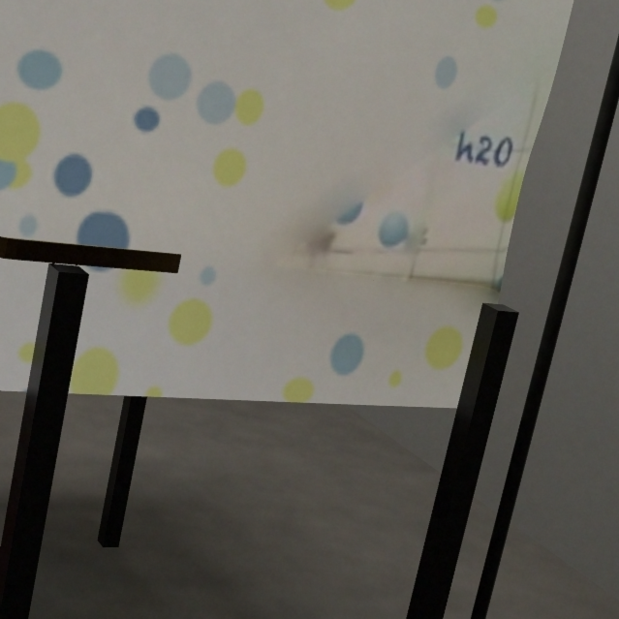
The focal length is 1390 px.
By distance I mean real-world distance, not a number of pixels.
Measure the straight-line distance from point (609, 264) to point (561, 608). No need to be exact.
Roughly 0.7 metres.
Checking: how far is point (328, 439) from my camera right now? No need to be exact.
Roughly 3.3 metres.
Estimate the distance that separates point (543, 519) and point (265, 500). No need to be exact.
Roughly 0.6 metres.
